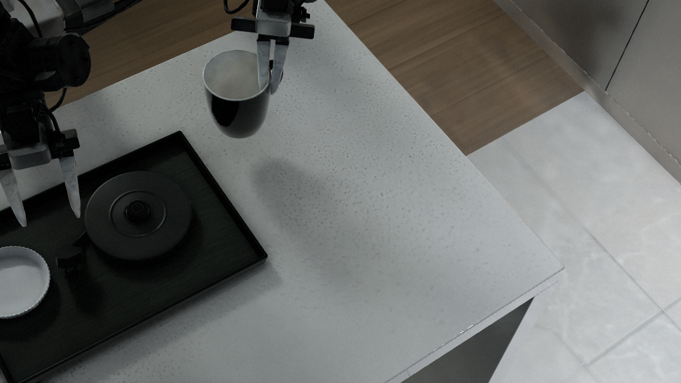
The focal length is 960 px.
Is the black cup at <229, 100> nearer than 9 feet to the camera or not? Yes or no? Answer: yes
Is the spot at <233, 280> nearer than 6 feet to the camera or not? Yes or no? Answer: yes
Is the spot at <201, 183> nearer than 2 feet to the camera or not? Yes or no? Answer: no
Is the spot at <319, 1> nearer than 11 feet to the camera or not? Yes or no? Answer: yes
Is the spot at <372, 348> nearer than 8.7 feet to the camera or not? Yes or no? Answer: yes
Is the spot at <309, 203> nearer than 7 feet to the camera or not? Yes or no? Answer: yes
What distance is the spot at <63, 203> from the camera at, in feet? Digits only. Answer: 4.3
